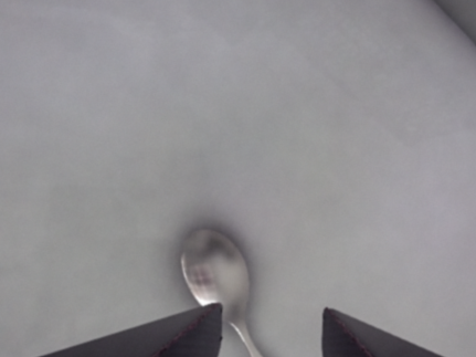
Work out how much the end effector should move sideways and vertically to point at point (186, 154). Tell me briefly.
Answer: Move the gripper 0.040 m left and 0.039 m up.
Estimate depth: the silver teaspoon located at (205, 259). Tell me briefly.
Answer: It's roughly 0.173 m from the lens.
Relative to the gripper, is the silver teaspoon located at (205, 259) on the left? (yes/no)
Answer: yes
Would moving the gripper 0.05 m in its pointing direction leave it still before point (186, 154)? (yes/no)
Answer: yes
